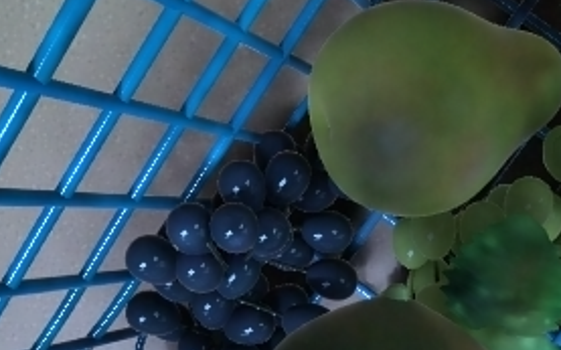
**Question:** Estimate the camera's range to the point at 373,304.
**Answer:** Depth: 131 mm.

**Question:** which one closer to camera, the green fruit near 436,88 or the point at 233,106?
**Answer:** Pretty sure it's the green fruit near 436,88.

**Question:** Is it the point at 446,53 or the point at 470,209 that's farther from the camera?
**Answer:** The point at 470,209 is farther.

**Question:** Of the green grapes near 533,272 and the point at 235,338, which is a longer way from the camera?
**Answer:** I think the point at 235,338.

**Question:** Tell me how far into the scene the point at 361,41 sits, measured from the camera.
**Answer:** The camera is 194 mm from the point at 361,41.

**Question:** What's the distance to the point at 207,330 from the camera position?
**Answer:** Close to 259 mm.

